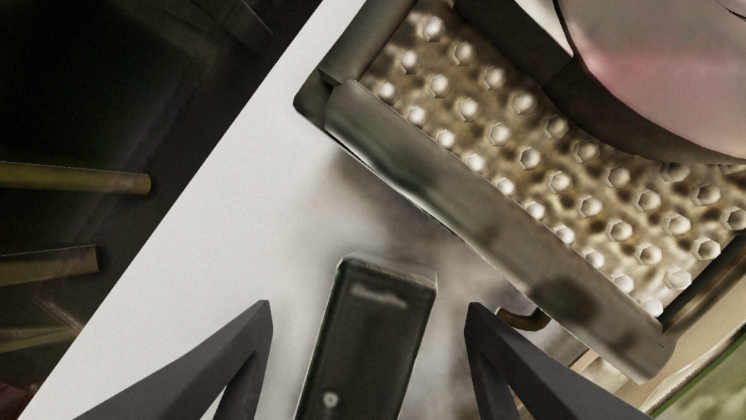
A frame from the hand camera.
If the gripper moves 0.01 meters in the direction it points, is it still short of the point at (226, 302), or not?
Yes.
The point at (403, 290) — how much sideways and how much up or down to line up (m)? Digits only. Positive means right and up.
(0.011, 0.006)
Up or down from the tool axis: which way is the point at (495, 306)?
down
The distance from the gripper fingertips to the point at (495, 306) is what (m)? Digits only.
0.056
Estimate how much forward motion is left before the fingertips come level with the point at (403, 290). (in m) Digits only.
0.005
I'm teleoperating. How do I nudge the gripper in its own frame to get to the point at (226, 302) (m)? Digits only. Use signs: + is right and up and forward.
(-0.060, -0.018, 0.025)
